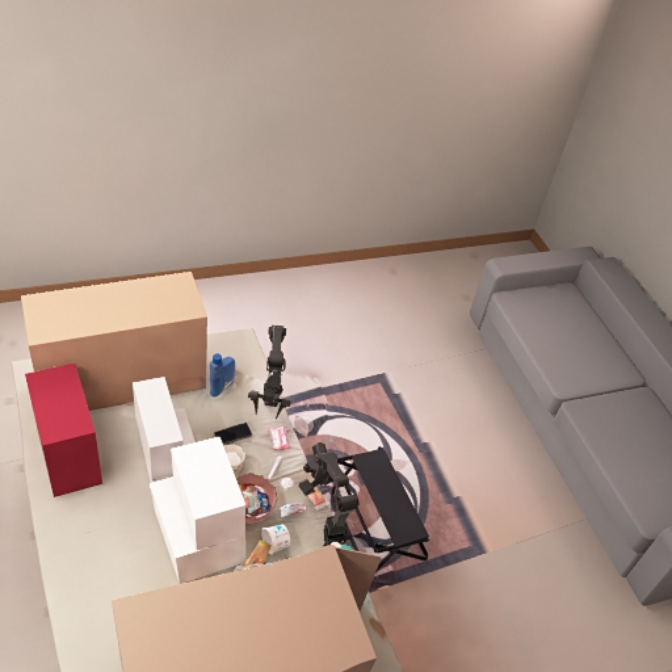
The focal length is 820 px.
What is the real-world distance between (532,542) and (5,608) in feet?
8.096

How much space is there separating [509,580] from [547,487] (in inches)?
24.53

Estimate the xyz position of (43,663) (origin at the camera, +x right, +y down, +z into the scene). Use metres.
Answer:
(-1.209, 1.355, 3.387)

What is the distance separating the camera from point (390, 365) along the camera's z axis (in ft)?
15.747

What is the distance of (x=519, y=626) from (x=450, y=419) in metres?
1.207

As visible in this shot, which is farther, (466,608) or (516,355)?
(516,355)

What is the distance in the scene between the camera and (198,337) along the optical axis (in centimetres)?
359.9

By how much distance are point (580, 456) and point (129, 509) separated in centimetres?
223.5

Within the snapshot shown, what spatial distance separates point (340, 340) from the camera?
4891mm

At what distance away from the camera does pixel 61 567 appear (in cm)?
316.0

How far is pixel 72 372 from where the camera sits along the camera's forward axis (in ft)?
11.072

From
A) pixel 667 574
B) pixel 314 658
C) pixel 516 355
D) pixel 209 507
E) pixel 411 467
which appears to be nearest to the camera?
pixel 314 658

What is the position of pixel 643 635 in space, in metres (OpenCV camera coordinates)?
(1.431, 1.394, 3.803)

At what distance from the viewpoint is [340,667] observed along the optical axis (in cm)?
255.9

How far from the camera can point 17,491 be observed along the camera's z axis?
3925 mm

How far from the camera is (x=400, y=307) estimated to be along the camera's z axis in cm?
515.7

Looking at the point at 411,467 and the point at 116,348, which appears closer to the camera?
the point at 116,348
